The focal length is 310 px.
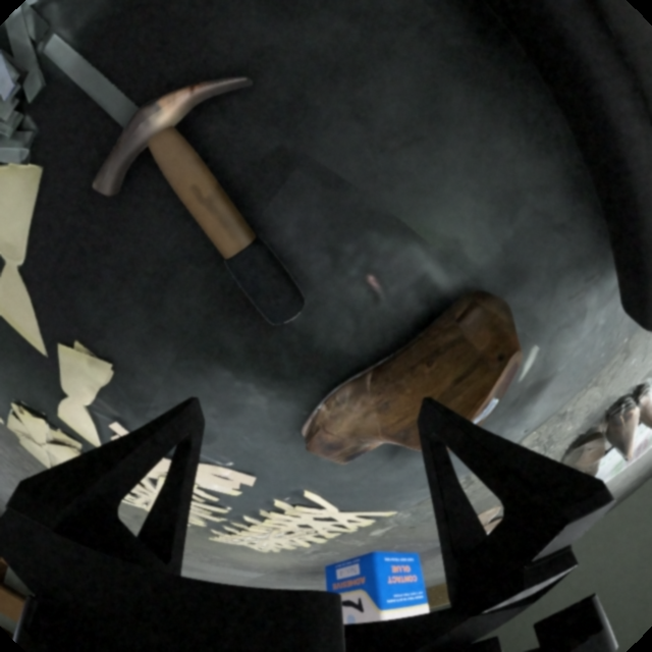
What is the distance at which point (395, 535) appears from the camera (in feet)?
1.969

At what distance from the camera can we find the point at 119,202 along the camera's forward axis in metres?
0.181

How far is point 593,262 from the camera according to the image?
0.229 m

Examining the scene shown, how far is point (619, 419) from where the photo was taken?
38.2cm

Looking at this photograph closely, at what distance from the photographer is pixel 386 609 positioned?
533 mm

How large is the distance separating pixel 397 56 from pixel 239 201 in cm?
14.9

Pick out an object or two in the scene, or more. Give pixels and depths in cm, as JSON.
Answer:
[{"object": "loose grey strip", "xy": [91, 75], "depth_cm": 11.9}, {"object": "hammer", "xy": [158, 132], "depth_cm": 14.4}]

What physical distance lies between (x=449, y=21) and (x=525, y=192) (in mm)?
145

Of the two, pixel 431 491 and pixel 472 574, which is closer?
pixel 472 574

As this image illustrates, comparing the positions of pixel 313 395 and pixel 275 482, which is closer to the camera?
pixel 313 395

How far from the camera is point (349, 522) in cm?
50.2

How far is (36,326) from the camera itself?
0.750 feet

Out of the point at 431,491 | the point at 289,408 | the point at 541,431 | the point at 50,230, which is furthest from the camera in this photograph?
the point at 541,431

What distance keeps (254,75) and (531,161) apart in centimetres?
21.3

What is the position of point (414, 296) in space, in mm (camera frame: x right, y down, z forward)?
(72, -24, 243)

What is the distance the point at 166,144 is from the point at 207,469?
383 millimetres

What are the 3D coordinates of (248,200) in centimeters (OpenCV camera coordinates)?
(-5.3, -8.6, 19.3)

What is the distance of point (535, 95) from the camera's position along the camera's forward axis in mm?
148
